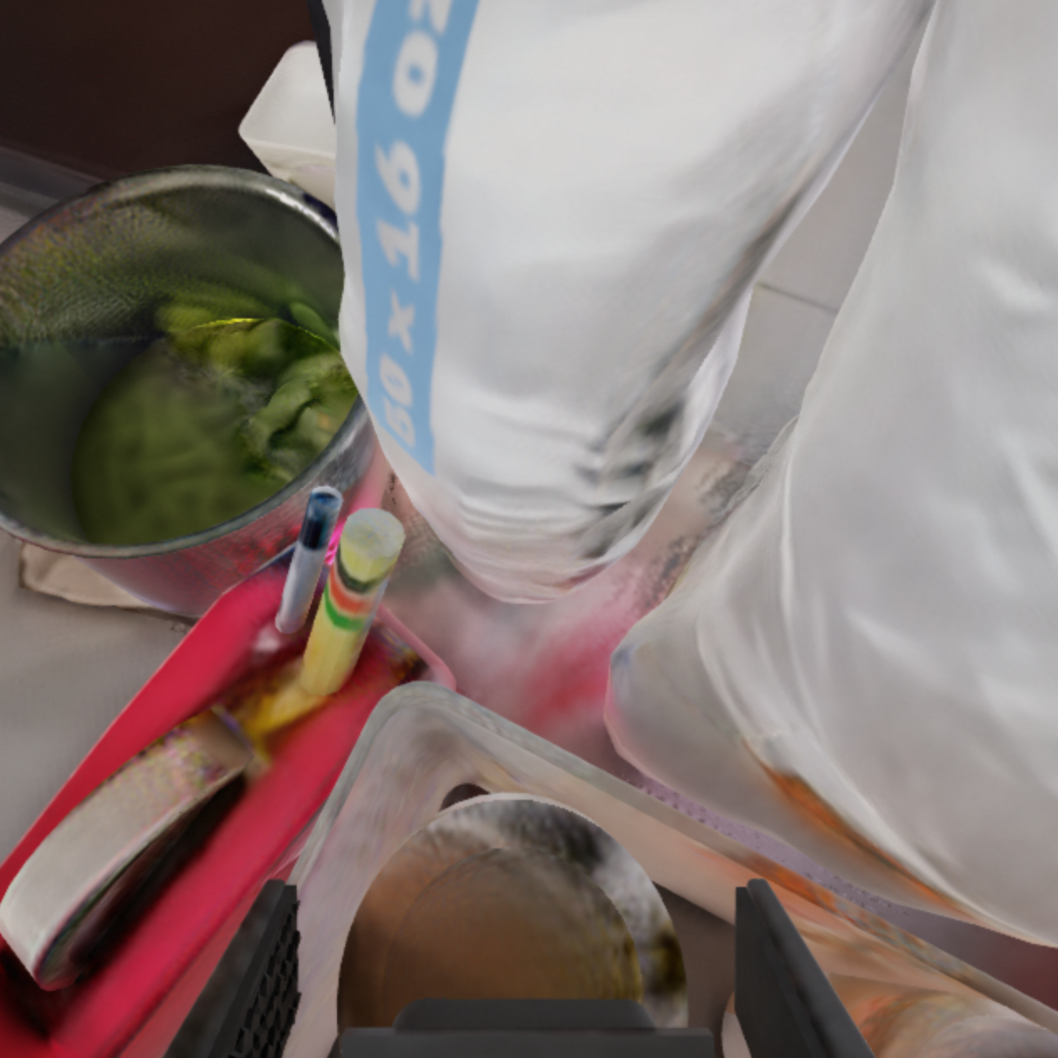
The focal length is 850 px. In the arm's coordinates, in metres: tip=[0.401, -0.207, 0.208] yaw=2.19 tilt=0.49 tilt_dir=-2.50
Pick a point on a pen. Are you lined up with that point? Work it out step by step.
Pen: pixel (311, 554)
Spot straight below the gripper: (518, 889)
Offset right in the image ≈ -0.058 m
Offset up in the image ≈ 0.089 m
Image right, in the arm's axes = (cos(yaw), sin(yaw)) = (cos(2.19), sin(2.19)) = (-0.580, 0.814)
Image up, in the arm's axes = (-sin(yaw), cos(yaw)) = (-0.814, -0.580)
Move = offset right × image right + offset up × image up = -0.058 × (-0.580, 0.814) + 0.089 × (-0.814, -0.580) = (-0.039, -0.099) m
Target = tip + move = (0.401, -0.207) + (-0.039, -0.099) = (0.362, -0.306) m
Distance to move = √((-0.039)² + (-0.099)²) = 0.106 m
Lined up (within 0.02 m)? 0.106 ≥ 0.02, so no
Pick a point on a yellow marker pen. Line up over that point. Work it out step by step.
Yellow marker pen: pixel (317, 674)
Spot straight below the gripper: (518, 889)
Offset right in the image ≈ -0.057 m
Offset up in the image ≈ 0.059 m
Image right, in the arm's axes = (cos(yaw), sin(yaw)) = (cos(2.19), sin(2.19)) = (-0.580, 0.814)
Image up, in the arm's axes = (-sin(yaw), cos(yaw)) = (-0.814, -0.580)
Move = offset right × image right + offset up × image up = -0.057 × (-0.580, 0.814) + 0.059 × (-0.814, -0.580) = (-0.015, -0.081) m
Target = tip + move = (0.401, -0.207) + (-0.015, -0.081) = (0.386, -0.288) m
Distance to move = √((-0.015)² + (-0.081)²) = 0.082 m
Lined up already (within 0.02 m)? 0.082 ≥ 0.02, so no
